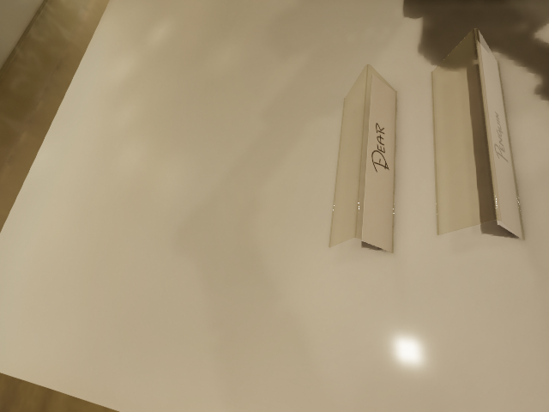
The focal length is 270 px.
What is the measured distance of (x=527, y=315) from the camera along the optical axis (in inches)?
8.59

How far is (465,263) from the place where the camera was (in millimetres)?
244

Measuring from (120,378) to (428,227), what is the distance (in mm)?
385

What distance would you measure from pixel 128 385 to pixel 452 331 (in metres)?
0.34

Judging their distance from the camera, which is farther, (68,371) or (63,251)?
(63,251)

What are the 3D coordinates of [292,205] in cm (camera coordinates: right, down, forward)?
(2.0, -0.1, 32.3)

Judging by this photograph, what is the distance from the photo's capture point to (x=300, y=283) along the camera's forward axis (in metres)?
0.28

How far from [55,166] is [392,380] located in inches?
27.55

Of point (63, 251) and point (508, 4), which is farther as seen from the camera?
point (63, 251)

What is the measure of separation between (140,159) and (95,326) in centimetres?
27.0

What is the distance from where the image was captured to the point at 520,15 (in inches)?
12.43

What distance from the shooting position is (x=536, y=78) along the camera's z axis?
28.3 cm

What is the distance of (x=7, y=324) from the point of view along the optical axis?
0.42 m

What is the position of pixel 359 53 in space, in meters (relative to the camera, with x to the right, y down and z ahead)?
(0.116, -0.209, 0.375)

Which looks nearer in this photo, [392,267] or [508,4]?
[392,267]

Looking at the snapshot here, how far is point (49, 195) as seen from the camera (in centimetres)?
51.9

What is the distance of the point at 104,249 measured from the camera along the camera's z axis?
406mm
